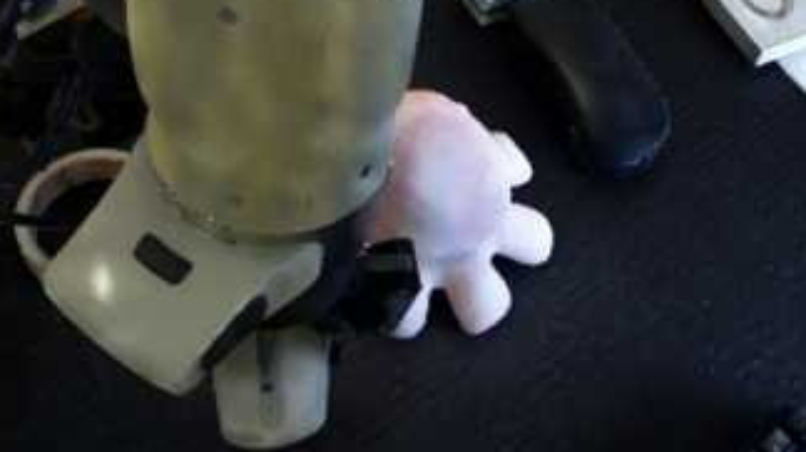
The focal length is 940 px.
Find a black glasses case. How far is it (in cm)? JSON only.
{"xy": [585, 103], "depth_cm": 67.4}
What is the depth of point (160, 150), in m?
0.308
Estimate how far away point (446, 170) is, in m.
0.557
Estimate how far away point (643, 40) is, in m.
0.779
